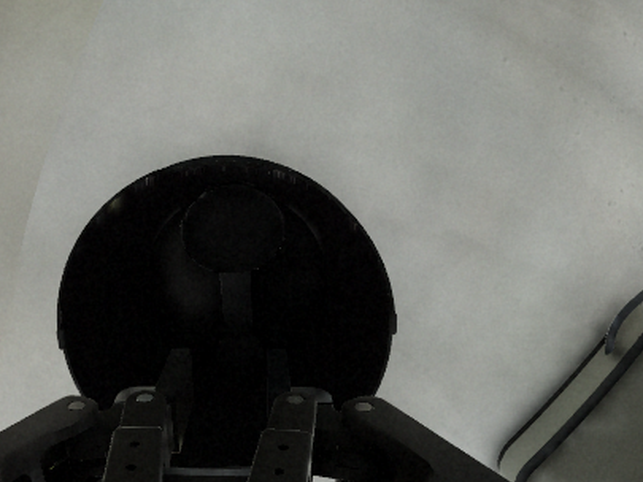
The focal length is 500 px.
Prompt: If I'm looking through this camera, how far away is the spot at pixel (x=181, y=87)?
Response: 27.2 centimetres.

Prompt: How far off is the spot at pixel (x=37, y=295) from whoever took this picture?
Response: 27.5 centimetres.

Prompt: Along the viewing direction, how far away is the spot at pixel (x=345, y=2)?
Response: 27.7 centimetres.

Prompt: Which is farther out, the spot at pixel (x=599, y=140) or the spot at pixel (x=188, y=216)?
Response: The spot at pixel (x=599, y=140).

